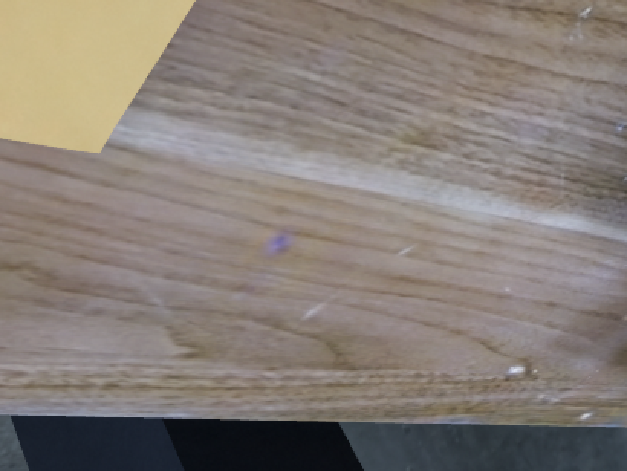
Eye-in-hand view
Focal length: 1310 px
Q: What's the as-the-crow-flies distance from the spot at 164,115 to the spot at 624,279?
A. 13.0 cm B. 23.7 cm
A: B
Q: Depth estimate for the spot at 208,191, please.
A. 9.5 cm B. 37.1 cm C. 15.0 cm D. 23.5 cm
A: B
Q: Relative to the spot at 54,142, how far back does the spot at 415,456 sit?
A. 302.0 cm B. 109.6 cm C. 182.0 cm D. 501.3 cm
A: B
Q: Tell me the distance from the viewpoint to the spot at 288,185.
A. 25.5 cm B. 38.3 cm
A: B
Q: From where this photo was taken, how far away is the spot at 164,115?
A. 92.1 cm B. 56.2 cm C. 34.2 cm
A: C
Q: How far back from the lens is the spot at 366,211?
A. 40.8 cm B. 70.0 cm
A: A
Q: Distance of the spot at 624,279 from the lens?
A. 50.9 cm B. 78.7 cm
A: A
